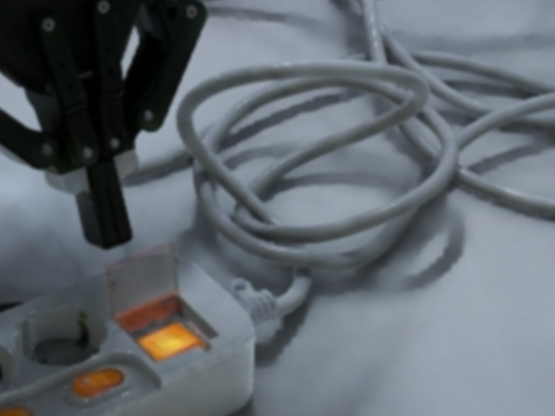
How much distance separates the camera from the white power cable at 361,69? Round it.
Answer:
Approximately 77 cm.
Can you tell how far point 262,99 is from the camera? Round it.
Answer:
Approximately 87 cm.
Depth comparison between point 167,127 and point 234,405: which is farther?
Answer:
Point 167,127.
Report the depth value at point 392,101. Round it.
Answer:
Approximately 85 cm.
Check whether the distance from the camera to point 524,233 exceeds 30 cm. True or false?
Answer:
True.
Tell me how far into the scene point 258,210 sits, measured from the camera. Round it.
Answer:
Approximately 82 cm.
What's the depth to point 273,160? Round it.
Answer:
Approximately 88 cm.
